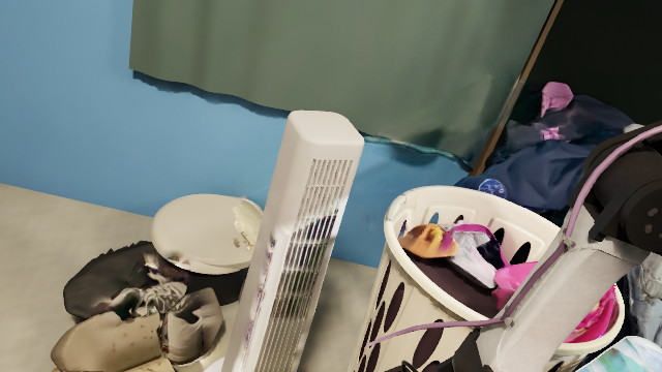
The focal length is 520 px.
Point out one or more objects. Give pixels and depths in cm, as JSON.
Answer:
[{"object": "round cream disc", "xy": [178, 230], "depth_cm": 141.4}, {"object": "white tower fan", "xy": [271, 281], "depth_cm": 97.6}, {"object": "cream laundry basket", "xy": [533, 229], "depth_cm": 114.8}]

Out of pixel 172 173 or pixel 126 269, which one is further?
pixel 172 173

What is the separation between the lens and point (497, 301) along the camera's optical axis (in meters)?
1.041

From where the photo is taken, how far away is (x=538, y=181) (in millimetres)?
1162

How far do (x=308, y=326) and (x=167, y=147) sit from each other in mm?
822

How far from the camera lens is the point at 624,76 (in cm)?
140.5

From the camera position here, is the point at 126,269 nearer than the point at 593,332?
No

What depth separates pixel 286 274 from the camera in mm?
966

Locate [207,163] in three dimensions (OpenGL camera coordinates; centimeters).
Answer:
(-38.9, 7.0, -162.8)

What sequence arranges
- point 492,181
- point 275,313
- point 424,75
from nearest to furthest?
point 275,313
point 492,181
point 424,75

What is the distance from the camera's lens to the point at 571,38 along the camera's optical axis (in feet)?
4.457

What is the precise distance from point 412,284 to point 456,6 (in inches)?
30.88

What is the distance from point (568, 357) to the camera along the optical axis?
849 mm

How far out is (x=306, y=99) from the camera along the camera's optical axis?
146.9cm

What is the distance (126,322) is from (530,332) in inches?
38.42

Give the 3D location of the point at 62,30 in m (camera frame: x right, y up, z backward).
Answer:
(-0.743, 0.431, -1.432)

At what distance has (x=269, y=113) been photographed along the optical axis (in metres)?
1.536

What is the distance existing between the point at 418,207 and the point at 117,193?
3.453ft
